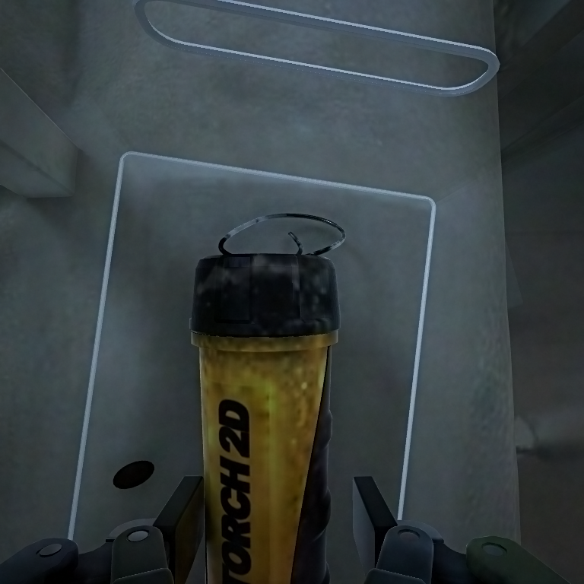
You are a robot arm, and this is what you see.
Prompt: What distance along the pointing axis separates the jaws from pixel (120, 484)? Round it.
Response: 2 centimeters

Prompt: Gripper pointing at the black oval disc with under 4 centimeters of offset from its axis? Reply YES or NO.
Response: NO

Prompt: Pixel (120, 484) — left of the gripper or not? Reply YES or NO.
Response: YES

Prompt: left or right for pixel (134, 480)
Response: left

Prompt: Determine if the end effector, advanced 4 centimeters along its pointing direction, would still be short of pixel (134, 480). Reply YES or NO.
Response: NO

